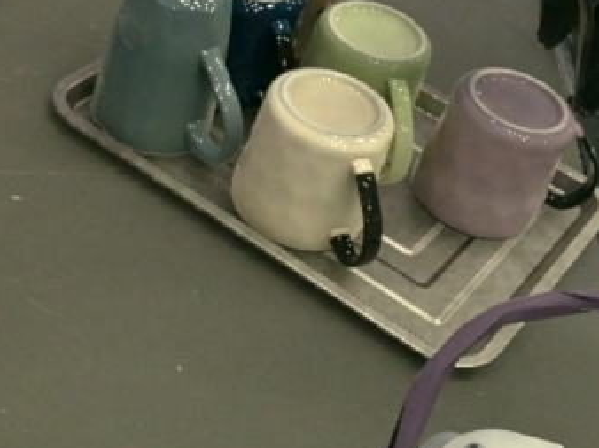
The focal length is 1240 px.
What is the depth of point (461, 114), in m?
0.809
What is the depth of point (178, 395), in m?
0.692
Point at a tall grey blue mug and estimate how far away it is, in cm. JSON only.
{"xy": [139, 80], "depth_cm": 80.0}
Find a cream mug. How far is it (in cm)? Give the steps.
Position in the image: (300, 126)
Edge pixels: (294, 251), (349, 76)
Size in pixels = sqrt((349 - 294)^2 + (251 - 76)^2) = 183 px
Physical size ≈ 11.7 cm
Depth = focal length * physical size / size in pixels = 1240 * 11.7 / 183 = 79.3 cm
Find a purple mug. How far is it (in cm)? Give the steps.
Position in the image: (502, 160)
Edge pixels: (472, 237), (551, 88)
Size in pixels = sqrt((551 - 472)^2 + (237 - 88)^2) = 169 px
Physical size ≈ 11.2 cm
Depth = focal length * physical size / size in pixels = 1240 * 11.2 / 169 = 82.2 cm
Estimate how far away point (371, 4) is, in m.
0.866
